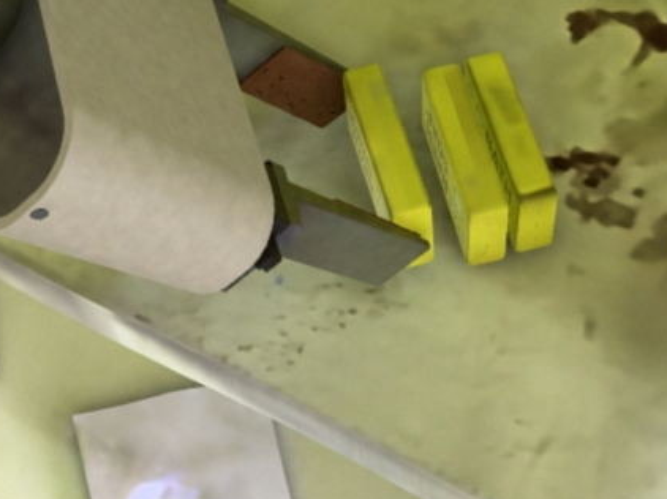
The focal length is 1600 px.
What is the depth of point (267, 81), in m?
0.59
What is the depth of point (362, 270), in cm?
56.5
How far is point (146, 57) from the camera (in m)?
0.48
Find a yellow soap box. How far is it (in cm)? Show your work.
Pixel: (389, 187)
Opposite edges: (356, 67), (421, 263)
Apparent size = √((421 - 356)² + (263 - 67)²) = 206 px
Real size ≈ 7.7 cm
Depth = focal length × real size / apparent size = 1600 × 7.7 / 206 = 59.8 cm
